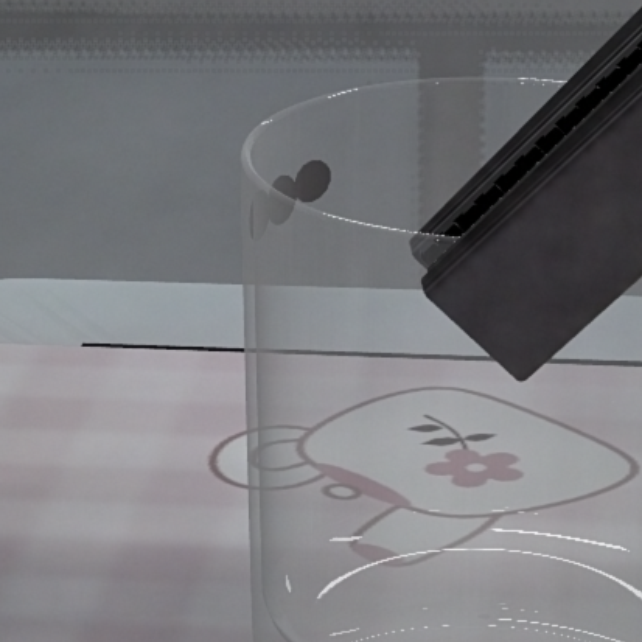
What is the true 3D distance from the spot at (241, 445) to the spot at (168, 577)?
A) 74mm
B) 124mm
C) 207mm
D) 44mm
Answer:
A)
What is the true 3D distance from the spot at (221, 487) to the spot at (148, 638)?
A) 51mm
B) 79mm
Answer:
B)
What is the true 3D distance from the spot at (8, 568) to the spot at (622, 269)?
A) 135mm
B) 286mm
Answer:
B)
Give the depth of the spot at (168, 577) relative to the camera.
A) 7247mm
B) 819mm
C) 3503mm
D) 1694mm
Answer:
B)
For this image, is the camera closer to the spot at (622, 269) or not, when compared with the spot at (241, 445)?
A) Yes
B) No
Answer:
A)
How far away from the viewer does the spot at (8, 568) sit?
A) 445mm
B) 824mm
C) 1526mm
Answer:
B)
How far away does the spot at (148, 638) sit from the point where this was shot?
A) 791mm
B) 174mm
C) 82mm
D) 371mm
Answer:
A)
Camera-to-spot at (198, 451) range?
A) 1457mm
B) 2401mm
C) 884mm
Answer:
C)
